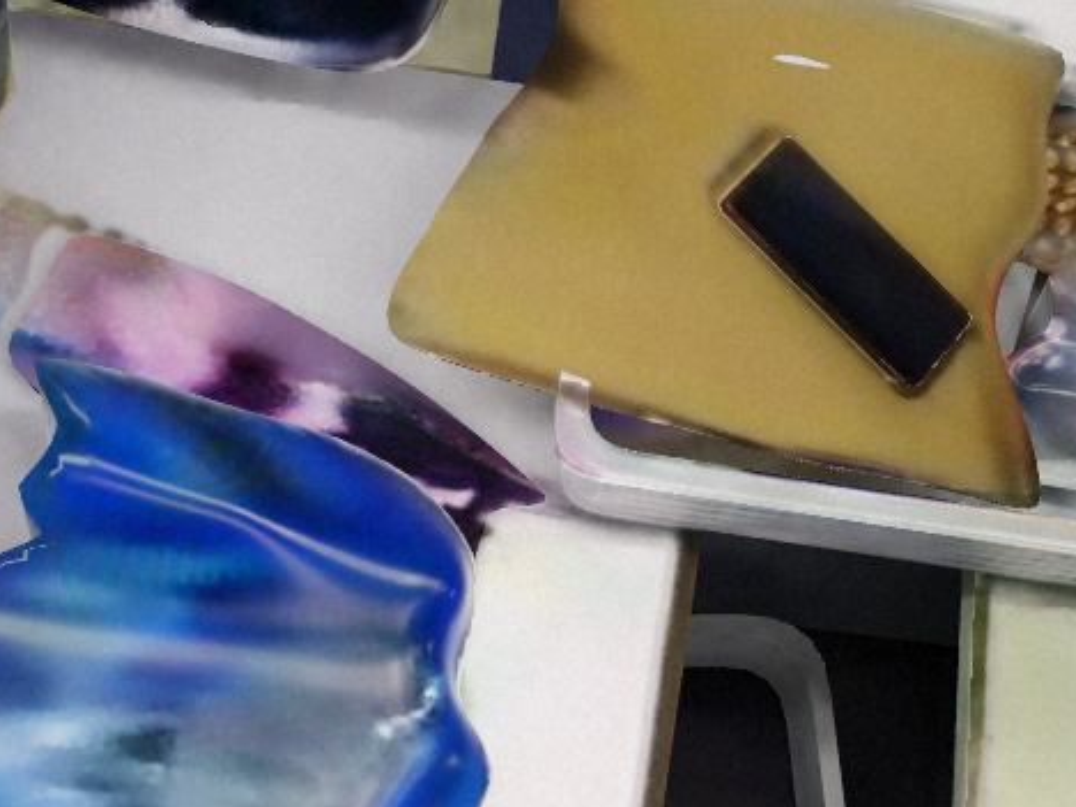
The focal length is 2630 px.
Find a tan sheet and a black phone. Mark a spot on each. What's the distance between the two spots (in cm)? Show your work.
Tan sheet: pixel (511, 249), depth ≈ 158.3 cm
Black phone: pixel (888, 309), depth ≈ 162.3 cm
Gap in the image plane ≈ 23.8 cm
Depth gap = 162.3 - 158.3 = 4.0 cm
Distance = sqrt(gap in the image plane^2 + depth gap^2) = sqrt(23.8^2 + 4.0^2) = 24.1 cm
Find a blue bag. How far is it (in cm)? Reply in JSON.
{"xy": [191, 571], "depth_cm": 152.0}
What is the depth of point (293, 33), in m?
1.66
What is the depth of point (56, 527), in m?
1.51
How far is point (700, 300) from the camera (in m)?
1.57
